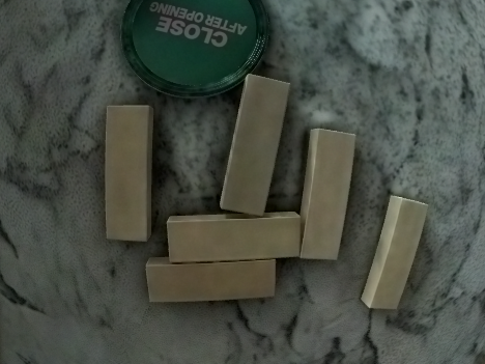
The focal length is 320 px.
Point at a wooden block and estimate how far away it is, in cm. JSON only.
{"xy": [326, 174], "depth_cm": 17.3}
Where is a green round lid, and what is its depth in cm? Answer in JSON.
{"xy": [193, 24], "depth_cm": 16.6}
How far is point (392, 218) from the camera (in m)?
0.185
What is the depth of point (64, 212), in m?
0.185
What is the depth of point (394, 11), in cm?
17.2
